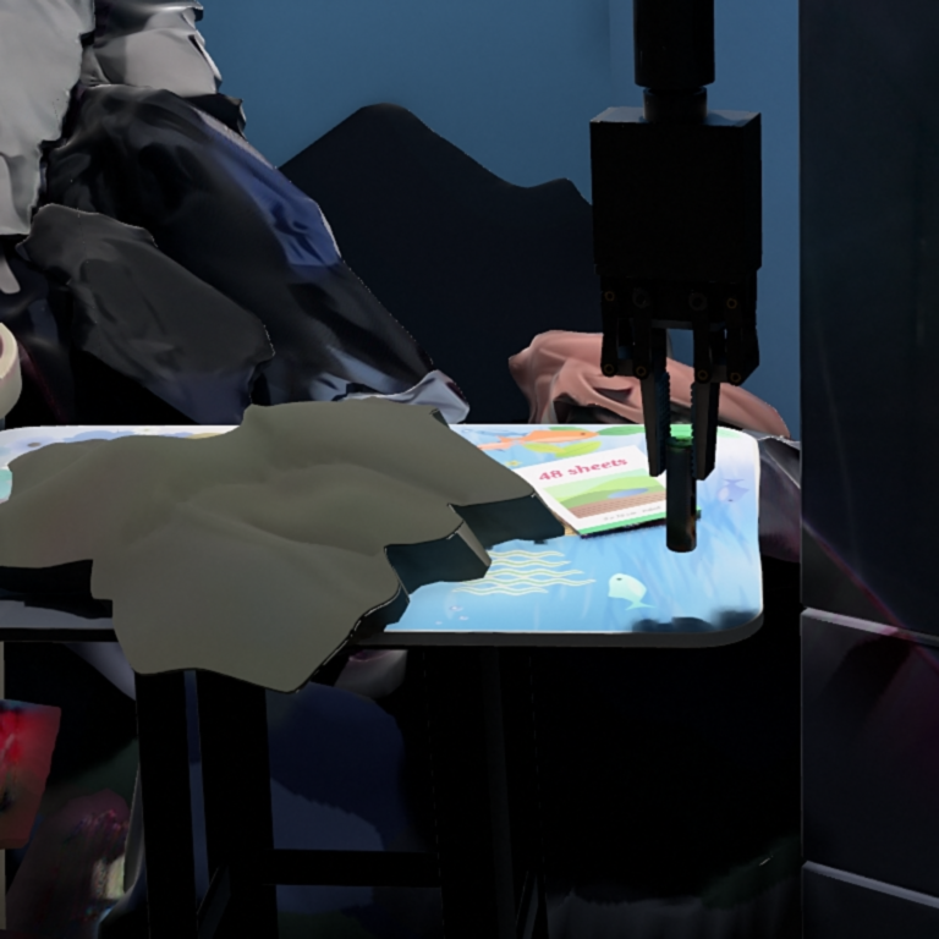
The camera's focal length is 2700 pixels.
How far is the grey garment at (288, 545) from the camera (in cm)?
176.2
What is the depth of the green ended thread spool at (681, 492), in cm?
166.2
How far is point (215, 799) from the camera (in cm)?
209.3
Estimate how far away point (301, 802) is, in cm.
228.1
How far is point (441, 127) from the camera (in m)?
2.975
